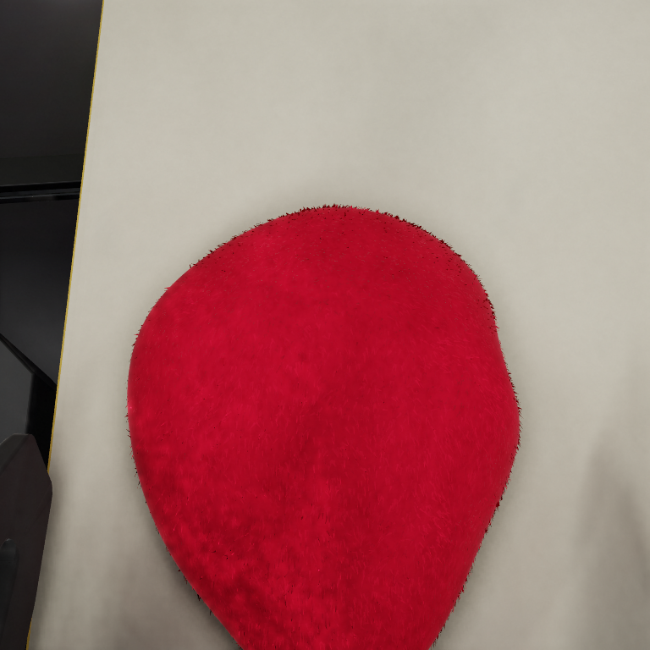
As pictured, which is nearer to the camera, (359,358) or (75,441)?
(359,358)

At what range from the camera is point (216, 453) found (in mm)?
108

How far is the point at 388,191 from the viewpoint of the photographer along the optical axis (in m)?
0.16

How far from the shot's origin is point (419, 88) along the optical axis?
171 millimetres

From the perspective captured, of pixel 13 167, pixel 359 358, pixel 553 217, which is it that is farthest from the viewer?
pixel 13 167

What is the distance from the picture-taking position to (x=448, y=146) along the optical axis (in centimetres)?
16.6

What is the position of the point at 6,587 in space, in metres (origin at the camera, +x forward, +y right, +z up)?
(0.107, -0.044, -0.036)

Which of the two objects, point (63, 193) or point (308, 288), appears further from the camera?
point (63, 193)

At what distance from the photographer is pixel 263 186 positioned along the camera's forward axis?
0.532 ft

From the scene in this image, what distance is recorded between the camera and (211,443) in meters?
0.11

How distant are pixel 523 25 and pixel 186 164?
8.4 cm

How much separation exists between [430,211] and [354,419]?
0.225 feet

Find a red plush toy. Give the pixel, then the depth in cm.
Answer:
[275,384], 10.6 cm

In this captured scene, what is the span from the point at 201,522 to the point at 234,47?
0.367 feet

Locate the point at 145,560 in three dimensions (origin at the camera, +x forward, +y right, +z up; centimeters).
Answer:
(13.5, -3.1, -4.1)

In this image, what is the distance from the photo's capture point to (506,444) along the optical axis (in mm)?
119

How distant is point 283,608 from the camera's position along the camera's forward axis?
0.11m
